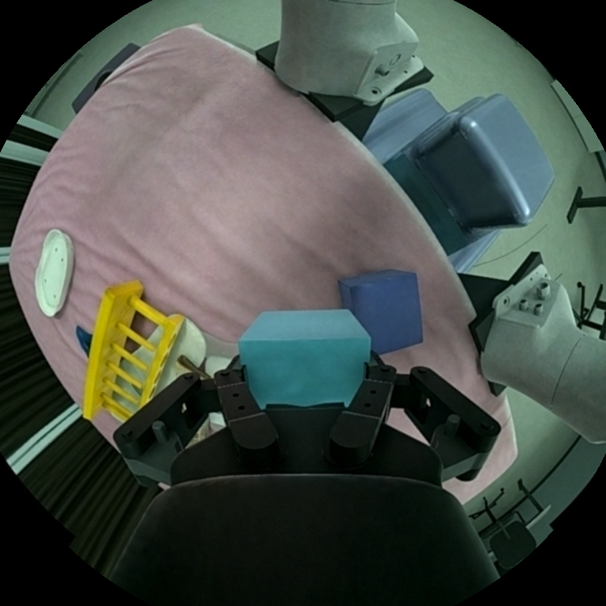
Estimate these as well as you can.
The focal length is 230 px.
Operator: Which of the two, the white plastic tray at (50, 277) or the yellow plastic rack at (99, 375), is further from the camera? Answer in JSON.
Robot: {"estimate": "white plastic tray"}
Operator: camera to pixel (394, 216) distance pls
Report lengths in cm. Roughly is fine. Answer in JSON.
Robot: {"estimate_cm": 25}
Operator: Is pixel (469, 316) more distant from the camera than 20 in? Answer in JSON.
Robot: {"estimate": false}
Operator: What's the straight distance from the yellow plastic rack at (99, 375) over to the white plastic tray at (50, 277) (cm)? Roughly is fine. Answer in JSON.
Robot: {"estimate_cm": 25}
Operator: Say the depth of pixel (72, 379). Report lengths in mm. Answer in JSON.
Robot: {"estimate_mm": 295}
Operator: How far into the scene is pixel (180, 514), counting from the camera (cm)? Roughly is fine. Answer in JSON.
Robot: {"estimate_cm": 2}
